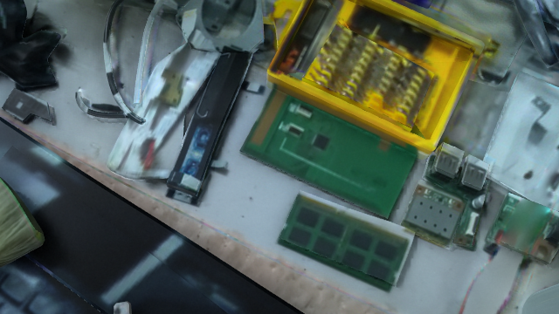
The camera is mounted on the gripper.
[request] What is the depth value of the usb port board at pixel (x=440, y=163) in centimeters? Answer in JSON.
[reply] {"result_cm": 34.1}
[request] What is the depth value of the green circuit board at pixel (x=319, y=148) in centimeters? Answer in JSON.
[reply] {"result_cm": 35.1}
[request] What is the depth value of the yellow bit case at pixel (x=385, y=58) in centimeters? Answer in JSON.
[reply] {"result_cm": 35.9}
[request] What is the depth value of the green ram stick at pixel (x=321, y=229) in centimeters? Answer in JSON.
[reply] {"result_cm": 33.7}
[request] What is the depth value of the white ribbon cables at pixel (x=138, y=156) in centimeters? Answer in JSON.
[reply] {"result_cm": 34.1}
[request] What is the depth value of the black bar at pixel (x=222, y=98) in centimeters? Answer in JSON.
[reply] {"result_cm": 35.4}
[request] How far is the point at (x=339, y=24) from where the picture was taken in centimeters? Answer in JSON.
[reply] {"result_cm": 36.5}
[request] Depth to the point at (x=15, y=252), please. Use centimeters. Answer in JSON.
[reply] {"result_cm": 28.5}
